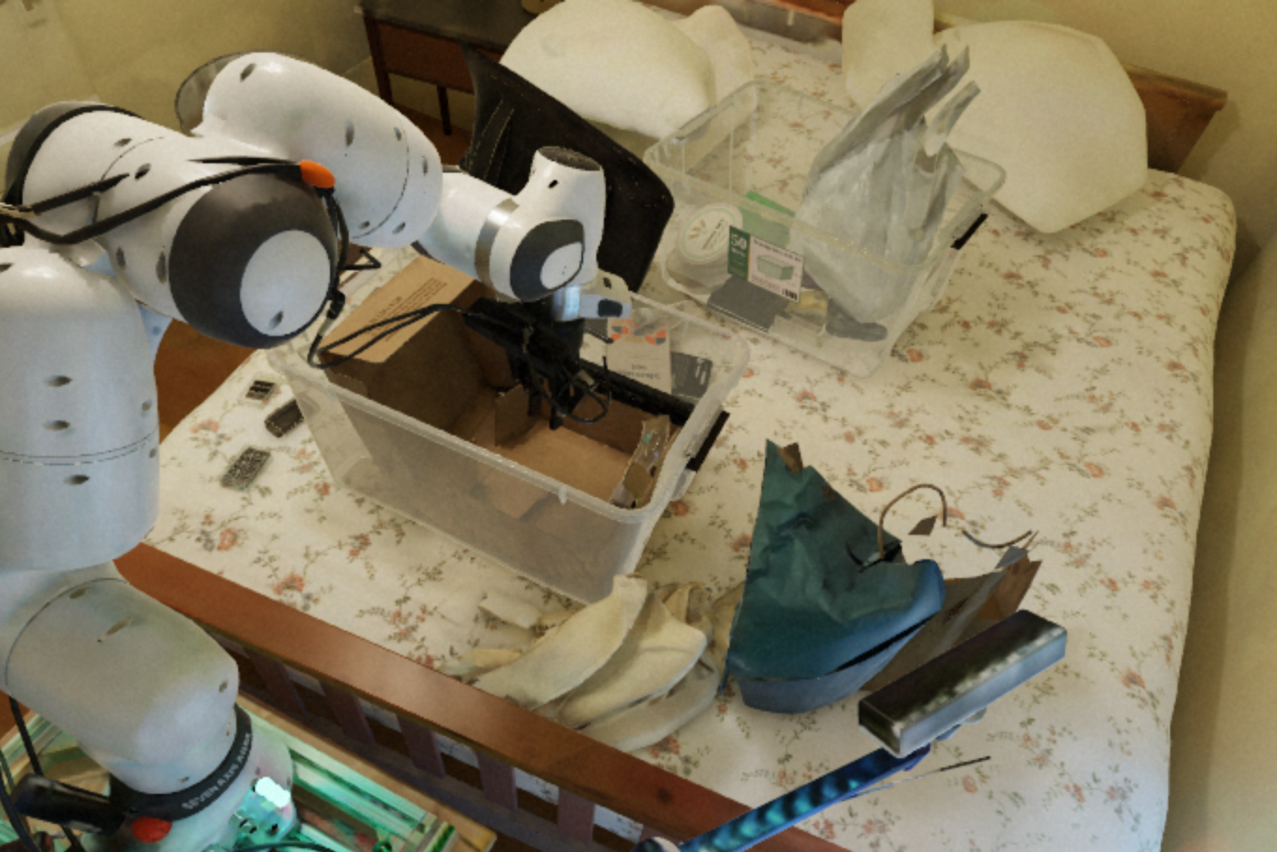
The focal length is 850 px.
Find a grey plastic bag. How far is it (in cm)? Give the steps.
Position in the image: (906, 186)
Edges: (851, 118), (967, 171)
Size in the image = √((967 − 851)² + (171 − 118)²) = 128 px
True size ≈ 23.1 cm
Distance from the camera = focal length × true size / size in the image = 850 × 23.1 / 128 = 153.4 cm
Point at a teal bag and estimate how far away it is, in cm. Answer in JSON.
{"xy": [803, 541], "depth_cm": 100.9}
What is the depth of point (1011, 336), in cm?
170.2
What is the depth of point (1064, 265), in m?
1.870
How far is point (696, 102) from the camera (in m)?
1.611
